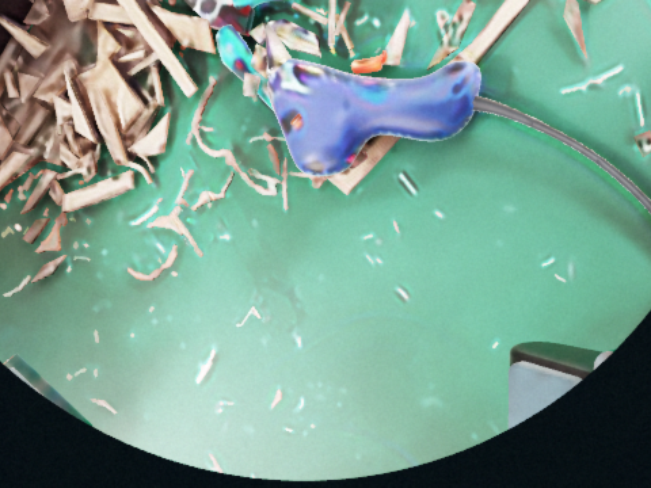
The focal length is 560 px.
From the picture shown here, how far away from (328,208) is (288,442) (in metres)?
0.137

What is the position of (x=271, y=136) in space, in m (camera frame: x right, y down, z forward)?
(-0.033, -0.067, 0.350)

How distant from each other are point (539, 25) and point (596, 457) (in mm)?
333

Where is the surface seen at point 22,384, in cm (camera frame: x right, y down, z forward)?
(-0.8, 0.4, 1.6)

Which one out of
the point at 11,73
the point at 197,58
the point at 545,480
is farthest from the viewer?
the point at 11,73

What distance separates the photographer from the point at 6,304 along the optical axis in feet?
1.323

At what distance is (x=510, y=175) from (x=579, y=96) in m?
0.054

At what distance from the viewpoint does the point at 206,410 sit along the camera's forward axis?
0.342 metres

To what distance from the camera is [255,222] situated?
0.347m

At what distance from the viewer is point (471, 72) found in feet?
0.948

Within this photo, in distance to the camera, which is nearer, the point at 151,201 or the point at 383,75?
the point at 383,75

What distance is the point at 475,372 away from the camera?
0.965 feet

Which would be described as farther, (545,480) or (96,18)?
(96,18)

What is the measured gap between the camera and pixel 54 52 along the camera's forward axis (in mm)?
413

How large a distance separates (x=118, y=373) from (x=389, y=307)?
184 mm

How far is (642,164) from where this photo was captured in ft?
0.918

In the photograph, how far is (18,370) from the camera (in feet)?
0.412
